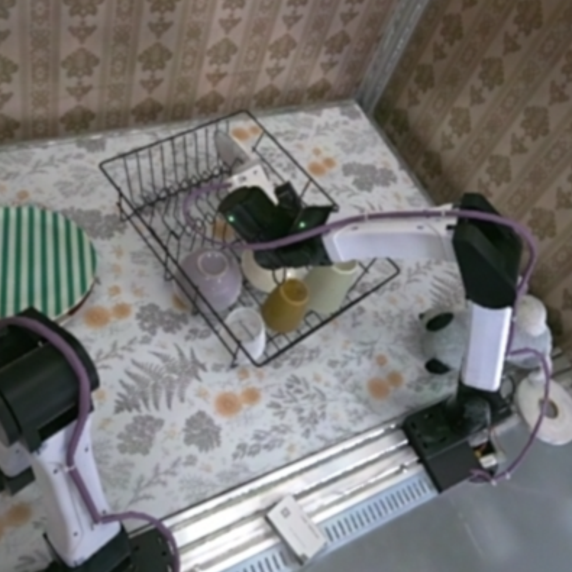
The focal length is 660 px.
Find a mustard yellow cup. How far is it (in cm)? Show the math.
Position in the image: (291, 293)
Edges: (268, 326), (307, 286)
Size in the image = √((307 - 268)² + (326 - 286)²) = 56 px
True size ≈ 9.7 cm
Depth = focal length × true size / size in the image = 660 × 9.7 / 56 = 114.3 cm
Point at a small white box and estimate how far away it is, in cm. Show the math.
Position in the image: (291, 513)
Edges: (280, 540), (309, 517)
Size in the image = √((309 - 280)² + (540 - 517)²) = 37 px
True size ≈ 5.0 cm
Depth = focal length × true size / size in the image = 660 × 5.0 / 37 = 89.2 cm
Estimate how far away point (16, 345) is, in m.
0.650
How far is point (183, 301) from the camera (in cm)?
108.4
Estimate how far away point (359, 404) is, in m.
1.087
